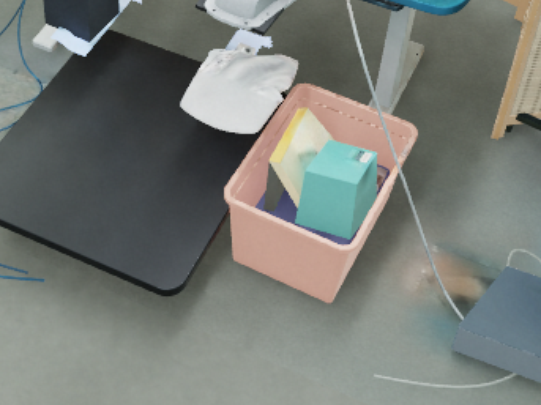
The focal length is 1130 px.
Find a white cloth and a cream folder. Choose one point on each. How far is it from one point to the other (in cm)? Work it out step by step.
White cloth: pixel (234, 98), depth ≈ 270.8 cm
Cream folder: pixel (295, 150), depth ≈ 276.8 cm
Offset in the image plane ≈ 20.1 cm
Depth offset = 276.8 − 270.8 = 6.0 cm
Distance = √(offset in the image plane² + depth offset²) = √(20.1² + 6.0²) = 21.0 cm
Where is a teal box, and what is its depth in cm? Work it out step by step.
Position in the image: (352, 185)
Opposite edges: (326, 233), (352, 145)
Span in the image = √((352 − 326)² + (233 − 145)²) = 92 px
True span ≈ 23.3 cm
Distance = focal length × true span ÷ span in the image = 1130 × 23.3 ÷ 92 = 286.2 cm
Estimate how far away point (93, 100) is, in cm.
304.3
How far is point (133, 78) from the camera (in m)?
3.10
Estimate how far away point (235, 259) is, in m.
2.88
